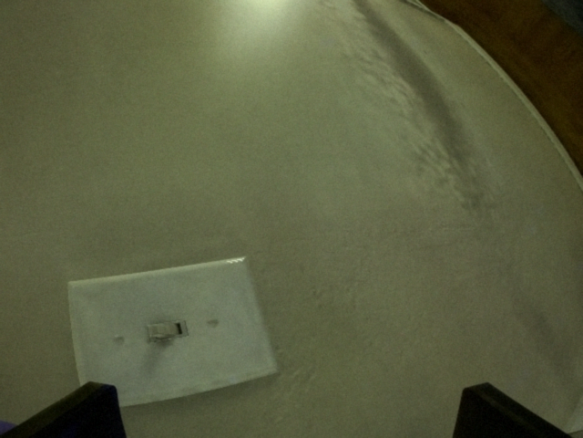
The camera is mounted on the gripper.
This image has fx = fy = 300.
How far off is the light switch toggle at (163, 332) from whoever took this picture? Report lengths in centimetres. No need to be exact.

15 centimetres

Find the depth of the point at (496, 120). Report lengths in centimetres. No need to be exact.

57 centimetres

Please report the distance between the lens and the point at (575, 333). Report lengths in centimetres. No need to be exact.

31 centimetres

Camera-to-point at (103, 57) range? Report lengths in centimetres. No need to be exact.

26 centimetres

